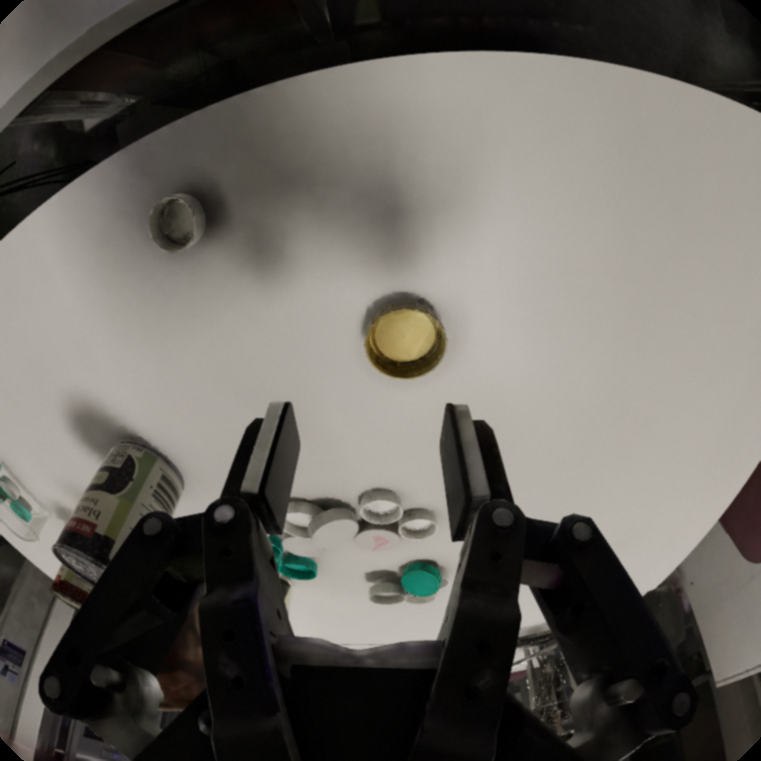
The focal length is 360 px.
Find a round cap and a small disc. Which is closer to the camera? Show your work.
Round cap: at (177, 221), depth: about 14.5 cm
Small disc: at (403, 324), depth: about 17.9 cm
Compare the depths: 14.5 < 17.9
Answer: round cap
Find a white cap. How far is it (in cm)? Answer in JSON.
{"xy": [428, 522], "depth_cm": 28.2}
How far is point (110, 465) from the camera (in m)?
0.210
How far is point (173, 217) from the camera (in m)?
0.144
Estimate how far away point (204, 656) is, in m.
0.043
